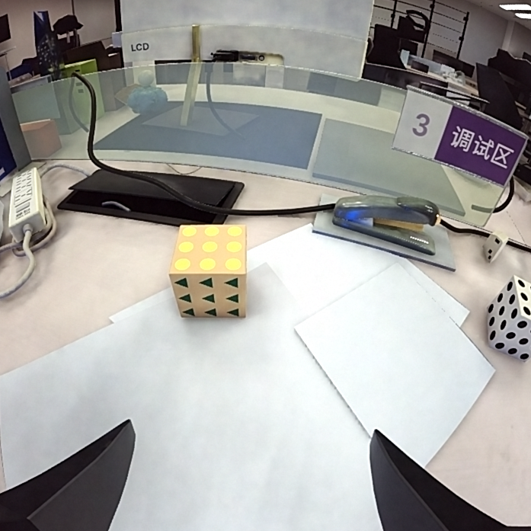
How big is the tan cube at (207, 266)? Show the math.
Physical size ≈ 7.9 cm
Edge pixels: (207, 224), (207, 317)
Size in the image = 317 - 224 = 93 px
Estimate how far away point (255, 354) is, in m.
0.236
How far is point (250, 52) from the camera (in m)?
0.427
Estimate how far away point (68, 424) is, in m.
0.180
